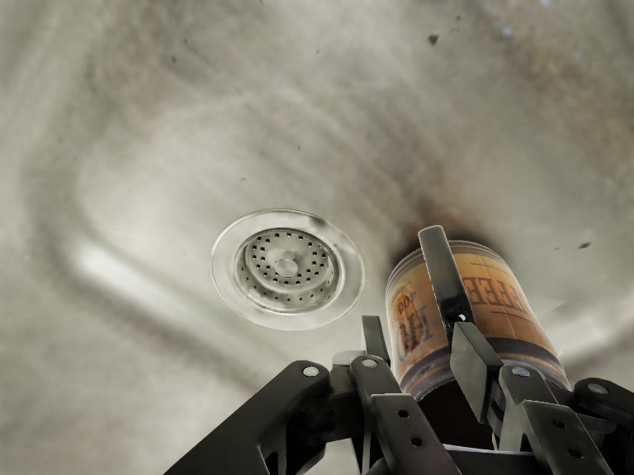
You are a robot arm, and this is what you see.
what depth is the sink strainer located at (x=279, y=256) at
Roughly is fine. -> Roughly 32 cm
what depth is point (x=213, y=436) at
Roughly is fine. -> Roughly 9 cm
what depth is point (x=249, y=322) at
Roughly is fine. -> Roughly 33 cm
what depth is point (x=336, y=144) at
Roughly is fine. -> Roughly 24 cm
